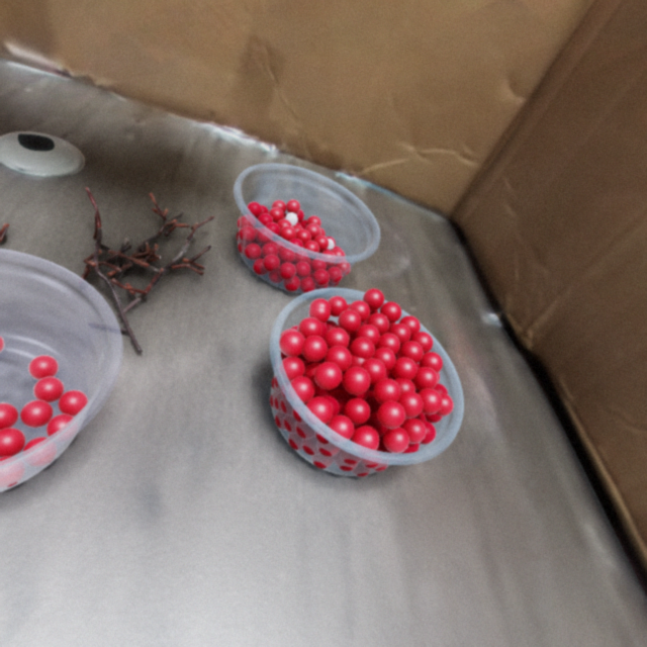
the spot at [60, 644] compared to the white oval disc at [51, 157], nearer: spot at [60, 644]
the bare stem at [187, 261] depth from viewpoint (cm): 31.6
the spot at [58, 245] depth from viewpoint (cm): 29.1
